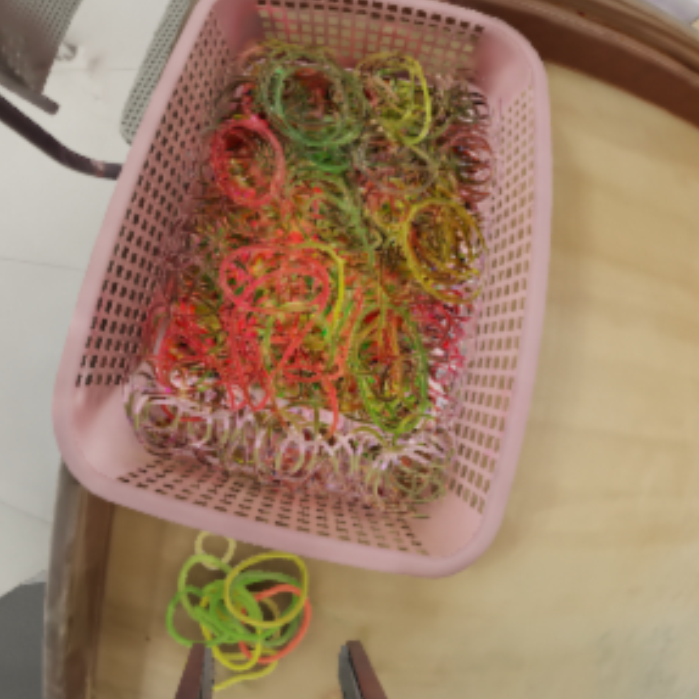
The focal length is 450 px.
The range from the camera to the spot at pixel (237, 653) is 17.1 centimeters.
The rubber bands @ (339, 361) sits 17.4 centimeters from the camera.
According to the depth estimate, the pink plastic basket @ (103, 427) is 14.7 centimeters from the camera.
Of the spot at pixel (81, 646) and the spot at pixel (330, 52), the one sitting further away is the spot at pixel (330, 52).
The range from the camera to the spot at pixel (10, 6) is 28.0 centimeters.
